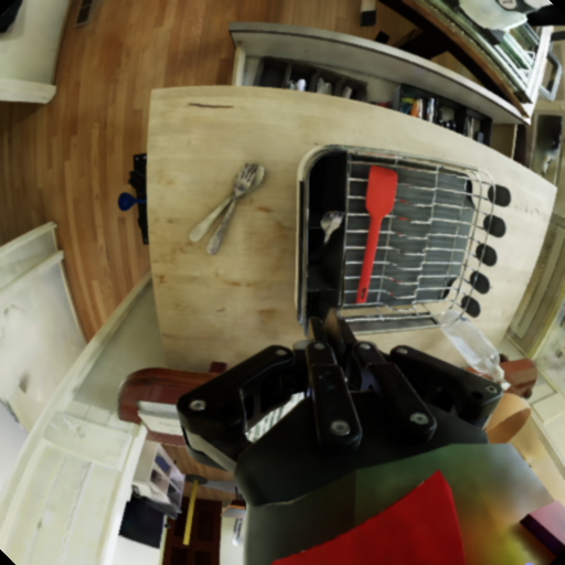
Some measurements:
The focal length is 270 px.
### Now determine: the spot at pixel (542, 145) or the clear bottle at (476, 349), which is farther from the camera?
The spot at pixel (542, 145), it's more distant.

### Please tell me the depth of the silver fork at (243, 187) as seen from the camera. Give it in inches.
17.8in or so.

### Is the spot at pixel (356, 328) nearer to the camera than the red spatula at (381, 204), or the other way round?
The closer one is the red spatula at (381, 204).

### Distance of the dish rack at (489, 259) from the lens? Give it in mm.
It's about 410mm away.

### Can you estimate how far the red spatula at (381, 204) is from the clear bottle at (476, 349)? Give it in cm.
Around 38.7cm.

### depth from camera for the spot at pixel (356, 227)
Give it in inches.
18.5in from the camera.

